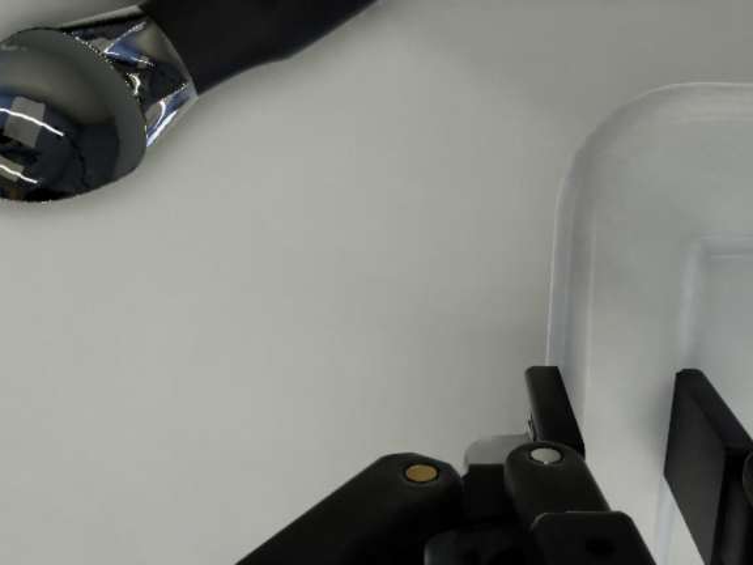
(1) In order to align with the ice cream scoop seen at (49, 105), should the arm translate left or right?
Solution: Hmm, left.
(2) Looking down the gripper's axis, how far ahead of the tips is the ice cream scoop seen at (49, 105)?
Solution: It's 8.9 centimeters.
